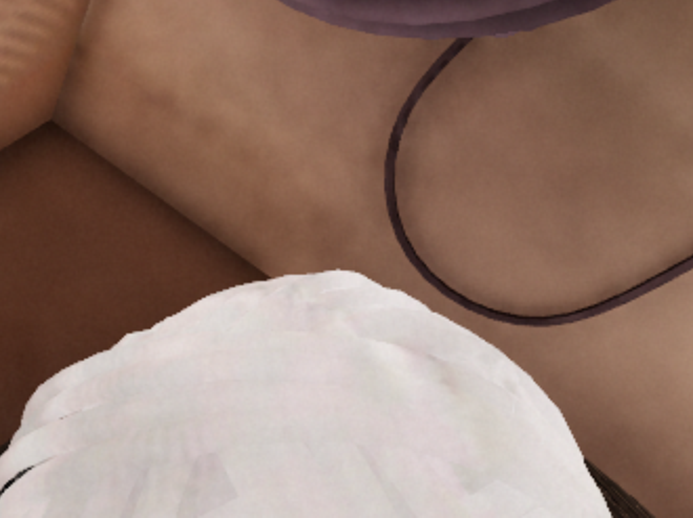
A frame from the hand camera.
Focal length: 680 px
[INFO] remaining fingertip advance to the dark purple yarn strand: 5.3 centimetres
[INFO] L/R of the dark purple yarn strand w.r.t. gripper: Right
